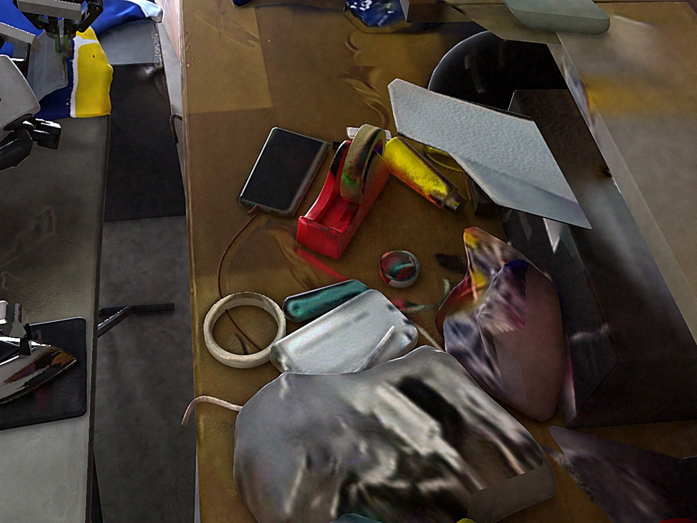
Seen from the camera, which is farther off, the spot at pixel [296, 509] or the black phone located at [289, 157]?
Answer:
black phone located at [289, 157]
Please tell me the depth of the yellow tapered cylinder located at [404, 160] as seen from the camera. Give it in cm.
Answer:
89.6
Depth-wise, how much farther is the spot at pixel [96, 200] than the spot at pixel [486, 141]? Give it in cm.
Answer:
28.7
